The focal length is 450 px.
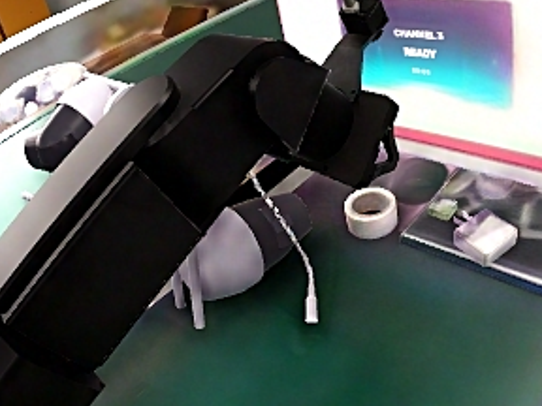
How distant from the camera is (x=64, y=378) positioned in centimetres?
19.4

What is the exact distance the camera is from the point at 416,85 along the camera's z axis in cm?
38.6

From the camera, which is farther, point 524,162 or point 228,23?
point 228,23

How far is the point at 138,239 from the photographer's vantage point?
22.0 cm

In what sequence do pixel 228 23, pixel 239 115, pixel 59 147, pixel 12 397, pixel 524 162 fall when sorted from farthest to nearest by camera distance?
1. pixel 228 23
2. pixel 59 147
3. pixel 524 162
4. pixel 239 115
5. pixel 12 397

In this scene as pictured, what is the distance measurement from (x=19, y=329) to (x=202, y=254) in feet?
0.728

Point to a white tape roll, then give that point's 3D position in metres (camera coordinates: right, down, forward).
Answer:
(377, 228), at (0.110, 0.027, 0.461)

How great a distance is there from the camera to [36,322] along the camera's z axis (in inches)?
7.51

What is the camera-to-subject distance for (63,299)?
7.80 inches

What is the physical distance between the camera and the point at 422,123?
1.328 feet

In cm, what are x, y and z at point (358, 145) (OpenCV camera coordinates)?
(5.9, -3.8, 30.0)

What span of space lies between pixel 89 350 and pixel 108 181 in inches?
3.53

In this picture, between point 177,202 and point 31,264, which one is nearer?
point 31,264

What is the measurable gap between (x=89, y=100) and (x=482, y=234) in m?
0.451

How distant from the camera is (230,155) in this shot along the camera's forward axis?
0.805 ft

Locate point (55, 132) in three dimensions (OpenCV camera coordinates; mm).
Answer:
(-249, -77, 479)

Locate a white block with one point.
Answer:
(486,228)

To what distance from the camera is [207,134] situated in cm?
23.1

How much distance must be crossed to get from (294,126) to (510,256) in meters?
0.266
